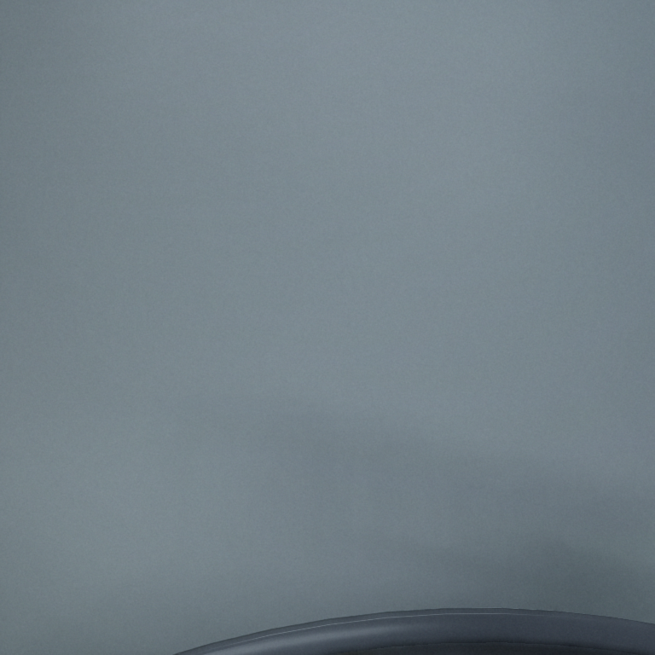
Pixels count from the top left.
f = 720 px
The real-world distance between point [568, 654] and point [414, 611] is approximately 0.018 metres.
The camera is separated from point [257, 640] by 0.065 metres.
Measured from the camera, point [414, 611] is 0.067 metres away.
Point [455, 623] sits 0.066 metres from the camera.
